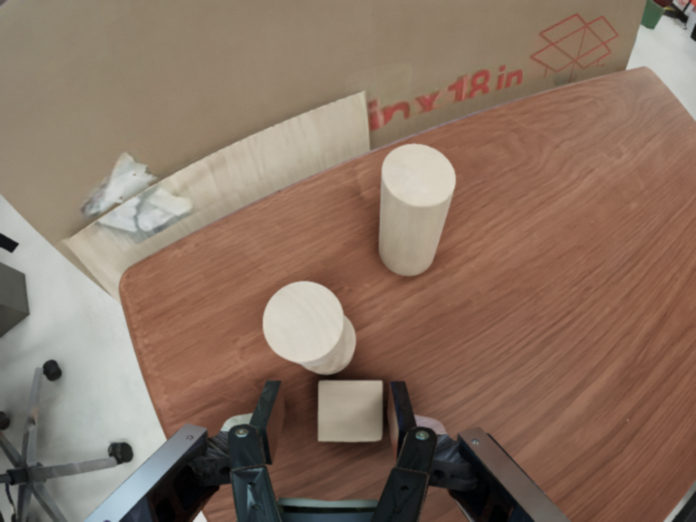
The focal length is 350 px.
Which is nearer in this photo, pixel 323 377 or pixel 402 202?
pixel 402 202

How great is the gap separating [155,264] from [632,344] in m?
0.306

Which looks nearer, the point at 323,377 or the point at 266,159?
the point at 323,377

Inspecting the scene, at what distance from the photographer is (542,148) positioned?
21.8cm

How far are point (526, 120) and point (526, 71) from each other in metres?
0.060

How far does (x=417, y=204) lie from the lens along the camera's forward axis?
0.439 feet

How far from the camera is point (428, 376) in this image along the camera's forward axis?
6.65 inches

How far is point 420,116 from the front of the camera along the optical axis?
23.7 cm

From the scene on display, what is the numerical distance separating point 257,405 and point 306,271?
78 millimetres

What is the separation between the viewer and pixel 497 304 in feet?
0.594

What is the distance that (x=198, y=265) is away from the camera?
189 mm

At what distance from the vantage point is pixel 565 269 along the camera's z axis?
188 mm

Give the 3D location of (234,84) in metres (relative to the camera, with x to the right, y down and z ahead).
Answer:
(-0.059, -0.092, 0.160)

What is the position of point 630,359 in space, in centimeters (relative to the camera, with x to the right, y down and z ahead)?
(18.1, 6.3, 16.7)

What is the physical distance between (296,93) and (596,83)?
11.48 inches

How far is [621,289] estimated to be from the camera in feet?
0.599

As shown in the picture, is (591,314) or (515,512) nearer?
(515,512)
